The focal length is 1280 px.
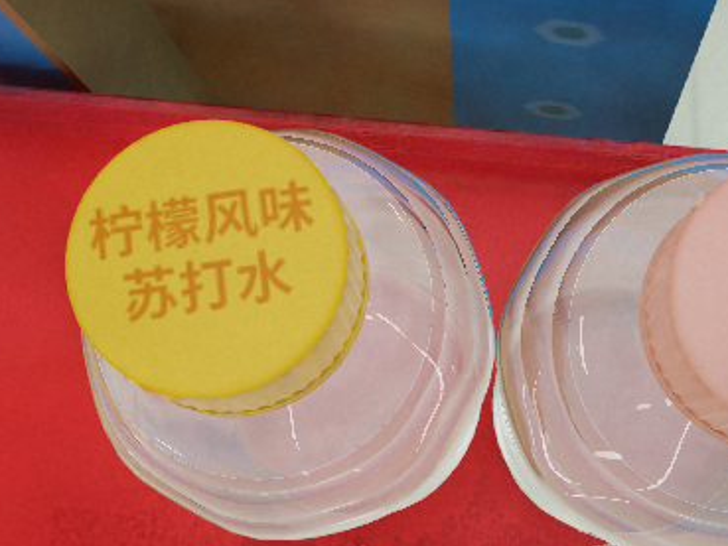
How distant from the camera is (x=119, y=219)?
5.32 inches

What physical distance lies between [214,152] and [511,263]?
20.3 cm

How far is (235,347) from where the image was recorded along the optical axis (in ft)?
0.43

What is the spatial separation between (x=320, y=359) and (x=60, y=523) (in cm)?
21.0

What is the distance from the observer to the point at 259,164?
0.443 feet

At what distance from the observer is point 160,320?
13.3 centimetres

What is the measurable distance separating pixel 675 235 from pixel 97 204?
0.06 metres

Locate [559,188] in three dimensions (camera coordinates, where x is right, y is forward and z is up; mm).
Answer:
(51, 333, 22)

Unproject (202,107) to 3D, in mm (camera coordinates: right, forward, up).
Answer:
(-40, 321, 41)

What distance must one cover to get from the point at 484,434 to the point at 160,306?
201mm

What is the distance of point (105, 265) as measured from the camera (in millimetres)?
134

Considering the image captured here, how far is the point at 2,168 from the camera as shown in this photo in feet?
1.14

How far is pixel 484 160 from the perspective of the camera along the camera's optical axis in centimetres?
33.1

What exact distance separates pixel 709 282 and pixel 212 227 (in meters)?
0.05

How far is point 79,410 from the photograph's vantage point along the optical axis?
13.14 inches

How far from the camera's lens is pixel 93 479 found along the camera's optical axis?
330 mm

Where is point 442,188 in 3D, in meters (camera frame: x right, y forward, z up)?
(0.021, 0.336, 0.022)
